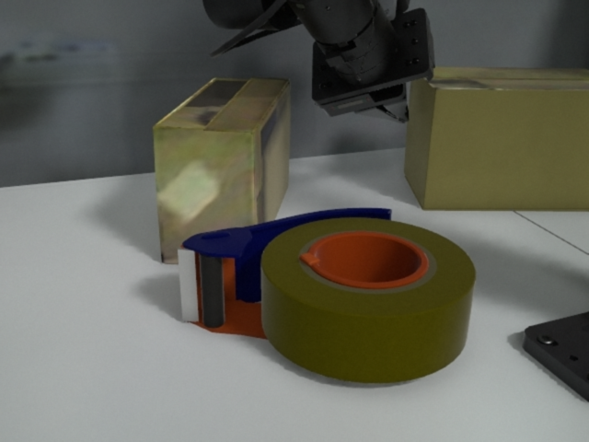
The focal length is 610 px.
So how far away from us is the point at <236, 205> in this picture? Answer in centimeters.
44.7
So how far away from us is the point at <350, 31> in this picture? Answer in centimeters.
44.7
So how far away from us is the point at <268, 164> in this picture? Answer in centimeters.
49.2
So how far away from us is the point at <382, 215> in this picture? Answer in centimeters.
43.4
